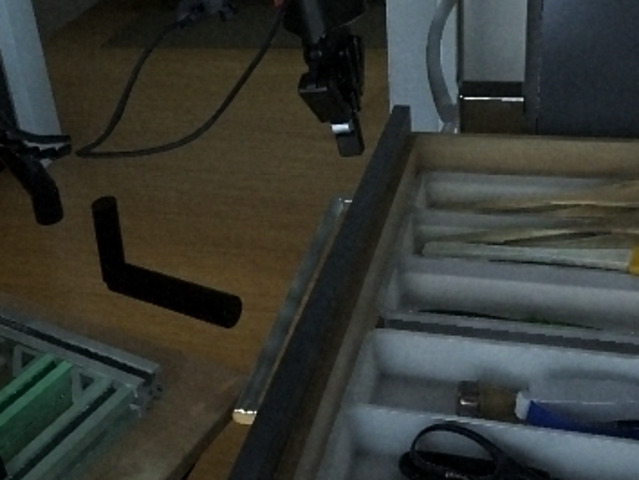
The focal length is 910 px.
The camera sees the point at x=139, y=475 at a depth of 78 centimetres.
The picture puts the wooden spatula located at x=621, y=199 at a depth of 96 centimetres.
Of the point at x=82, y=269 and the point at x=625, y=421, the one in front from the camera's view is the point at x=625, y=421.
